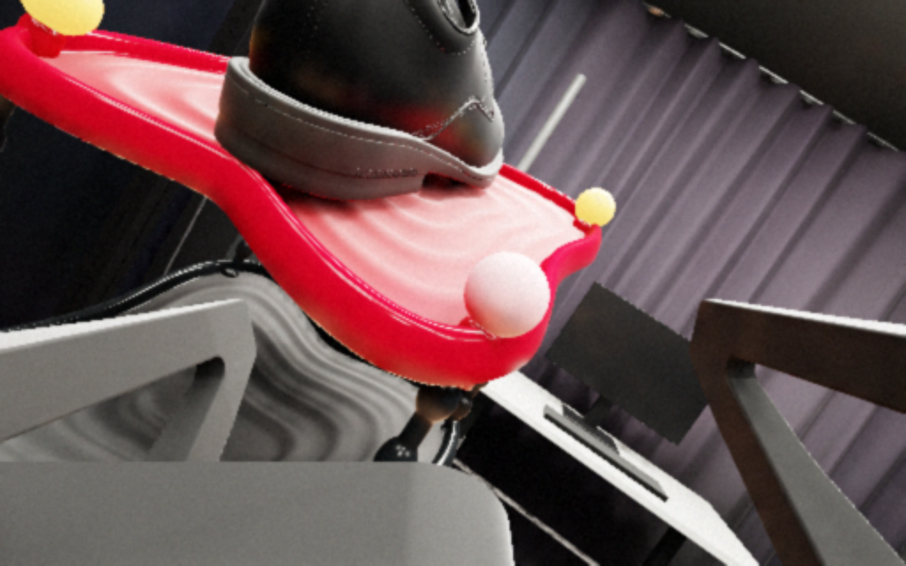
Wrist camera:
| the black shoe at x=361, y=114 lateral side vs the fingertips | left |
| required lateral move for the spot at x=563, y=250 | right |
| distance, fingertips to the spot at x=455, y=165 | 194 mm |
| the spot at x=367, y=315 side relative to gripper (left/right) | left |
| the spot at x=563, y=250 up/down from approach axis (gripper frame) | down by 51 mm |
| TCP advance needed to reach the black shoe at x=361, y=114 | 115 mm |
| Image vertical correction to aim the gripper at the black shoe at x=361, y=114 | up |
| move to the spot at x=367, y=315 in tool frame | left by 32 mm, down by 22 mm, forward by 45 mm |
